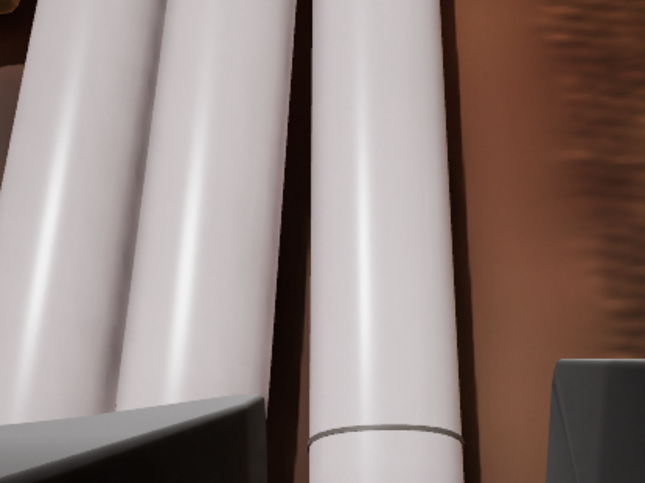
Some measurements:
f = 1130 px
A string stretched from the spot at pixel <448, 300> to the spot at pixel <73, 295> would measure 0.040 m.
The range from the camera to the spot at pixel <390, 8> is 0.135 m.
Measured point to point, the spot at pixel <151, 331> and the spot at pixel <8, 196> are 0.024 m apart.
